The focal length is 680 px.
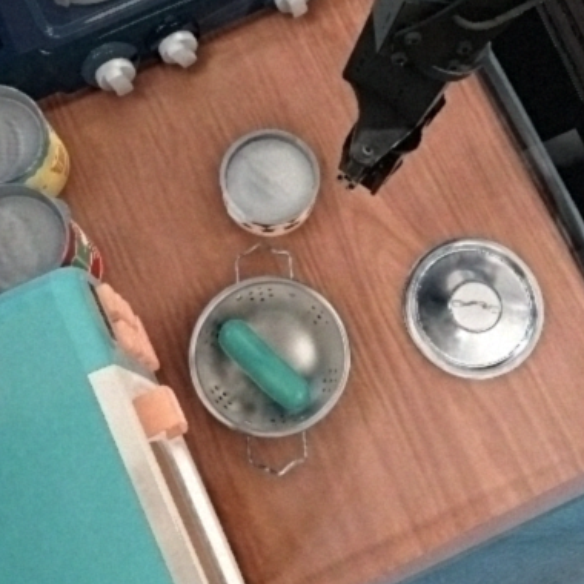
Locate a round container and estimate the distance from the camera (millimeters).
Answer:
[283, 165], 461 millimeters

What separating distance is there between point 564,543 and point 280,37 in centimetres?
47.3

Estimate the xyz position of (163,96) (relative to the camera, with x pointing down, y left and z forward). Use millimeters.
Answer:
(-142, 93, 493)

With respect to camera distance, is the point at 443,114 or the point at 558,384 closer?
the point at 558,384

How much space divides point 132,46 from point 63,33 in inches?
1.80

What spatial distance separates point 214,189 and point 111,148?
79 millimetres

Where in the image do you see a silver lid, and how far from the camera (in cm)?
(474,301), 45.6 cm

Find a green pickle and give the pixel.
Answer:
(254, 346)

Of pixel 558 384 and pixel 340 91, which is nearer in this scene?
pixel 558 384

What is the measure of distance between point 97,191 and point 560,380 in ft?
1.139

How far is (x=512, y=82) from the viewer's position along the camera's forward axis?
2.584ft

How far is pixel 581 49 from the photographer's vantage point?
548 mm

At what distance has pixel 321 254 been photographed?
1.560ft

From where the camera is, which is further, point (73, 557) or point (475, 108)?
point (475, 108)

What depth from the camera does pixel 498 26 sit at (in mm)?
263

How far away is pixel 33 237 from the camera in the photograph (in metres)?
0.393

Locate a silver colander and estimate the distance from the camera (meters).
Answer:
(206, 361), 0.433 meters

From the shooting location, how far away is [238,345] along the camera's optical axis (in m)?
0.426

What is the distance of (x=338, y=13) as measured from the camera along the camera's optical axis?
51.2cm

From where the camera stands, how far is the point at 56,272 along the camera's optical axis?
324 millimetres

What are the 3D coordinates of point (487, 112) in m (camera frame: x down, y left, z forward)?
(-0.133, -0.146, 0.502)
